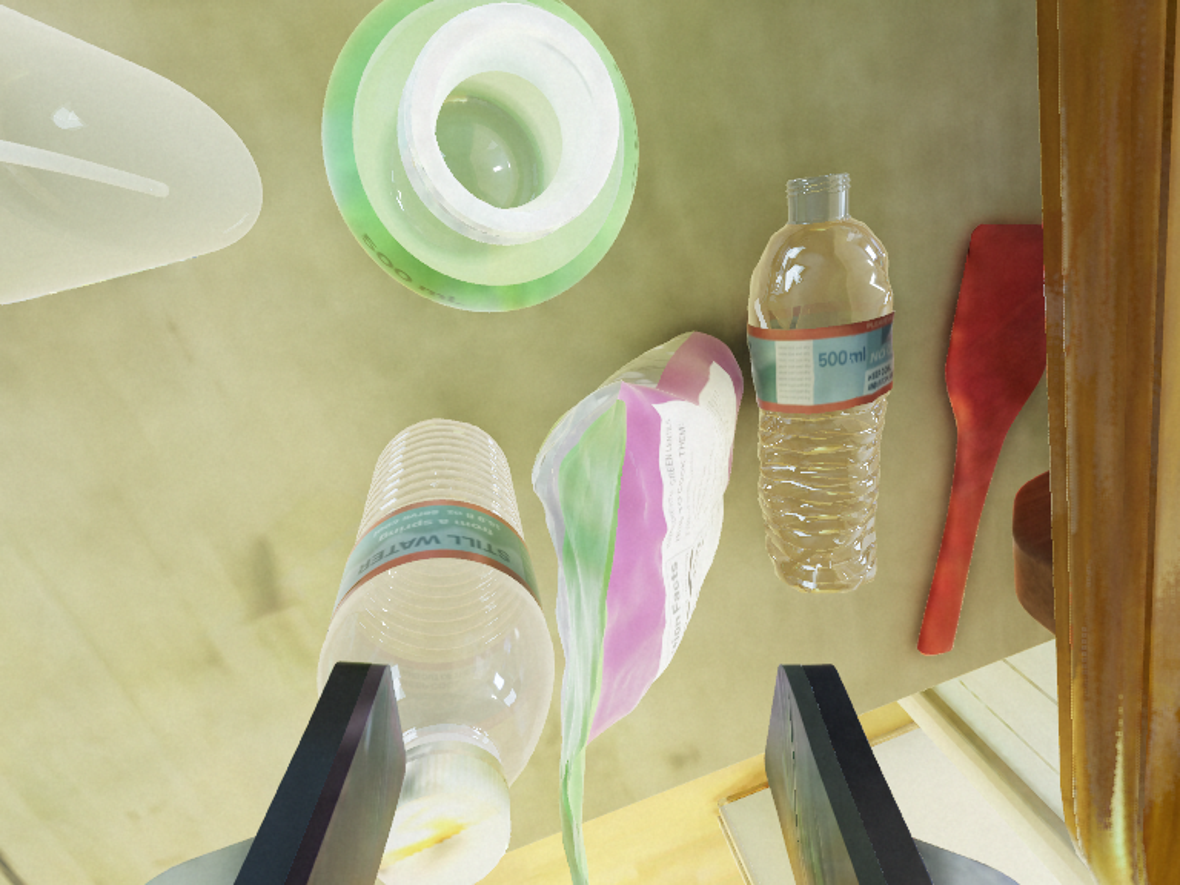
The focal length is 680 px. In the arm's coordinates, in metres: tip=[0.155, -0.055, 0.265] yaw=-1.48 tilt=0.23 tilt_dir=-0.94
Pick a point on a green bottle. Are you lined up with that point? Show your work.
Green bottle: at (440, 171)
Spot straight below the gripper: (493, 358)
Gap right in the picture ~ -0.016 m
Gap up in the picture ~ 0.072 m
Picture right, in the arm's axes = (cos(yaw), sin(yaw)) = (cos(-1.48), sin(-1.48)) = (0.091, -0.996)
Picture up, in the arm's axes = (-sin(yaw), cos(yaw)) = (0.996, 0.091)
Move = gap right * picture right + gap up * picture up = -0.016 * (0.091, -0.996) + 0.072 * (0.996, 0.091) = (0.070, 0.022) m
Goal = tip + move = (0.155, -0.055) + (0.070, 0.022) = (0.225, -0.033) m
Distance to move = sqrt(0.070**2 + 0.022**2) = 0.073 m
Lined up (within 0.02 m)? 0.073 >= 0.02, so no
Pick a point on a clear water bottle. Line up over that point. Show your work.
Clear water bottle: at (802, 294)
Spot straight below the gripper: (493, 358)
Gap right in the picture ~ 0.123 m
Gap up in the picture ~ 0.031 m
Picture right, in the arm's axes = (cos(yaw), sin(yaw)) = (cos(-1.48), sin(-1.48)) = (0.091, -0.996)
Picture up, in the arm's axes = (-sin(yaw), cos(yaw)) = (0.996, 0.091)
Move = gap right * picture right + gap up * picture up = 0.123 * (0.091, -0.996) + 0.031 * (0.996, 0.091) = (0.042, -0.120) m
Goal = tip + move = (0.155, -0.055) + (0.042, -0.120) = (0.197, -0.175) m
Distance to move = sqrt(0.042**2 + (-0.120)**2) = 0.127 m
Already lined up (within 0.02 m)? 0.127 >= 0.02, so no
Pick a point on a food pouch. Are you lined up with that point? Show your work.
Food pouch: at (609, 450)
Spot straight below the gripper: (493, 358)
Gap right in the picture ~ 0.010 m
Gap up in the picture ~ 0.025 m, after correcting for the viewing angle (in raw pixels, the point is below the landing spot)
Picture right, in the arm's axes = (cos(yaw), sin(yaw)) = (cos(-1.48), sin(-1.48)) = (0.091, -0.996)
Picture up, in the arm's axes = (-sin(yaw), cos(yaw)) = (0.996, 0.091)
Move = gap right * picture right + gap up * picture up = 0.010 * (0.091, -0.996) + 0.025 * (0.996, 0.091) = (0.026, -0.008) m
Goal = tip + move = (0.155, -0.055) + (0.026, -0.008) = (0.181, -0.063) m
Distance to move = sqrt(0.026**2 + (-0.008)**2) = 0.027 m
Lined up (within 0.02 m)? 0.027 >= 0.02, so no
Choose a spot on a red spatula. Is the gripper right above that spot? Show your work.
Red spatula: at (993, 361)
Spot straight below the gripper: (493, 358)
Gap right in the picture ~ 0.249 m
Gap up in the picture ~ -0.012 m
Picture right, in the arm's axes = (cos(yaw), sin(yaw)) = (cos(-1.48), sin(-1.48)) = (0.091, -0.996)
Picture up, in the arm's axes = (-sin(yaw), cos(yaw)) = (0.996, 0.091)
Move = gap right * picture right + gap up * picture up = 0.249 * (0.091, -0.996) + (-0.012) * (0.996, 0.091) = (0.011, -0.249) m
Goal = tip + move = (0.155, -0.055) + (0.011, -0.249) = (0.166, -0.304) m
Distance to move = sqrt(0.011**2 + (-0.249)**2) = 0.249 m
Lined up (within 0.02 m)? 0.249 >= 0.02, so no
